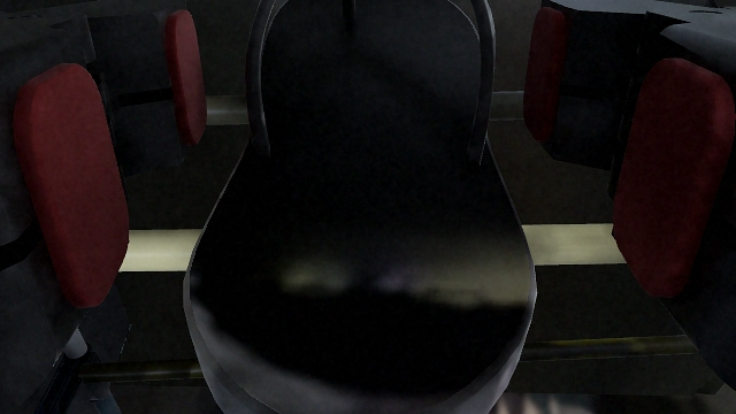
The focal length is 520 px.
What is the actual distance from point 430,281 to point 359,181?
4.0 cm

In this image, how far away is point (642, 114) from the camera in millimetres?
86

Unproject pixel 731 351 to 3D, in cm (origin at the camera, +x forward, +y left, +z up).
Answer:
(6.8, -4.8, -1.9)

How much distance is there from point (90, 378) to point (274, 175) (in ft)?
0.795

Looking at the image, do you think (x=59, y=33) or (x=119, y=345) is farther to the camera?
(x=119, y=345)

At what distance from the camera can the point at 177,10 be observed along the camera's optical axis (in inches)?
5.47

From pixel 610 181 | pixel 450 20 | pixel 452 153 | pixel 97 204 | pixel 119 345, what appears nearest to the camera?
pixel 97 204

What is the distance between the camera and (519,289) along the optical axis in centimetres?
10.8

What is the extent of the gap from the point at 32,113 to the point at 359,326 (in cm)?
6.4

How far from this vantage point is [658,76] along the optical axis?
81 millimetres

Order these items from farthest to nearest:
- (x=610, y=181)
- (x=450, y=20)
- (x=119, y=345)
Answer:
(x=119, y=345) > (x=450, y=20) > (x=610, y=181)

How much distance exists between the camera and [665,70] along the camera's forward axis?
0.079 metres

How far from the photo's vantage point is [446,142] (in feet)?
0.507

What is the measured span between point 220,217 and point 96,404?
11.43 inches

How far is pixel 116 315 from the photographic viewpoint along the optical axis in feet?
1.629

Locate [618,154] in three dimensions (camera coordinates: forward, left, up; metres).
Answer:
(0.123, -0.059, 0.012)

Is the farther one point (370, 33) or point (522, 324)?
point (370, 33)

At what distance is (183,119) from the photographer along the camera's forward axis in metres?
0.134

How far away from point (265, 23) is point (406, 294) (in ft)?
0.306

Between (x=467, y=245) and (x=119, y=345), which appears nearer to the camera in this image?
(x=467, y=245)

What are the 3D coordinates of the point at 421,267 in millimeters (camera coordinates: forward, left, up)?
(112, -12, -13)

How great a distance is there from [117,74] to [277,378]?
0.262 ft

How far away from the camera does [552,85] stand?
13.2cm
